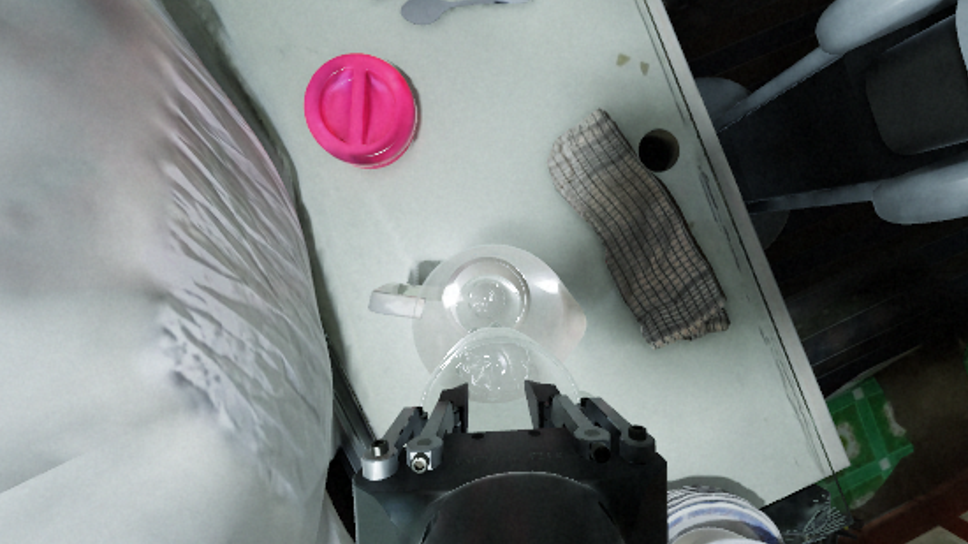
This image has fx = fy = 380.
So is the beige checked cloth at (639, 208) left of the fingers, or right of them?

right

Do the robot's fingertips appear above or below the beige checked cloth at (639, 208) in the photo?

below

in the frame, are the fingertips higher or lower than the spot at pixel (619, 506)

higher

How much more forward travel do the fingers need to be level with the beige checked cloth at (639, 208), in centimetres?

31.3

